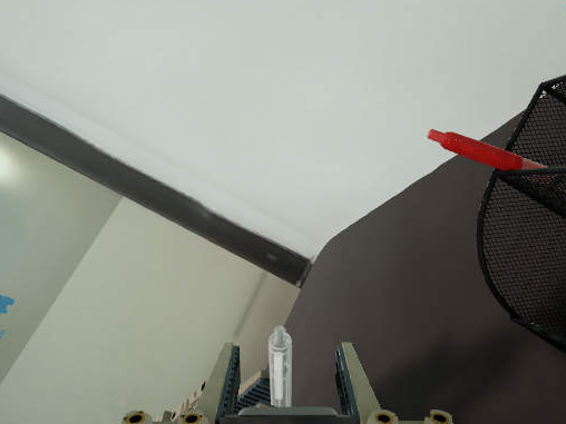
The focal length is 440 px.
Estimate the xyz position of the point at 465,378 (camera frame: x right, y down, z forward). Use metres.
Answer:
(0.144, 0.133, 0.341)

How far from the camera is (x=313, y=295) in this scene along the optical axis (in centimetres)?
83.3

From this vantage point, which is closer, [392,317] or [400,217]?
[392,317]

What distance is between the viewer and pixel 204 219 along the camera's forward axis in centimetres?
94.3

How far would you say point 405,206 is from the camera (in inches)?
25.20

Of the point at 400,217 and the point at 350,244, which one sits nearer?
the point at 400,217

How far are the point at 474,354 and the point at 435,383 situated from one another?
1.88 inches

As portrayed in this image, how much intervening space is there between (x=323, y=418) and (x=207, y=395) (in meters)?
0.09

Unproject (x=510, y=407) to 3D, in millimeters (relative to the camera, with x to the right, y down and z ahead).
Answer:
(153, 132, 288)

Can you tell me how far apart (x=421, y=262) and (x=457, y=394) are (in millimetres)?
189

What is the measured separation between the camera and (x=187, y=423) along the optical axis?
5.50 inches

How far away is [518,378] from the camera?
0.965ft

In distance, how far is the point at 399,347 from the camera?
0.46 metres

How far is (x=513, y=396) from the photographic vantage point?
291 mm

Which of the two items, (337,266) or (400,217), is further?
(337,266)

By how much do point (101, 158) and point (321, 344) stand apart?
0.59 m

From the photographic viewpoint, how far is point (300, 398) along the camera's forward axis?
2.074 feet
